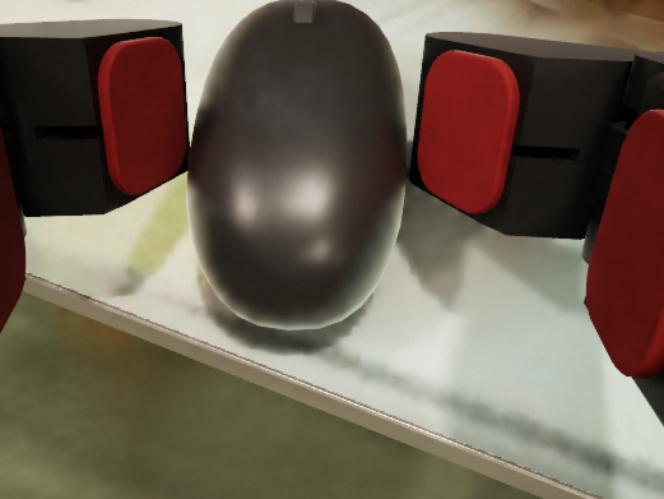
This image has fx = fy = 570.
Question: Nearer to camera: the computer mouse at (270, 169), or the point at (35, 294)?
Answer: computer mouse at (270, 169)

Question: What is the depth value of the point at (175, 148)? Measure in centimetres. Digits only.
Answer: 14.4

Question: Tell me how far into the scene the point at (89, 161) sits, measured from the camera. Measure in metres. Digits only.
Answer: 0.121

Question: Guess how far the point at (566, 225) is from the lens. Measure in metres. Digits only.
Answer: 0.126

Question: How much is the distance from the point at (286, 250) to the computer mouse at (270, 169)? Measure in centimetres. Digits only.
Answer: 1.9

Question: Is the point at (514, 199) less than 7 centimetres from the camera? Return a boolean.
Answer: False

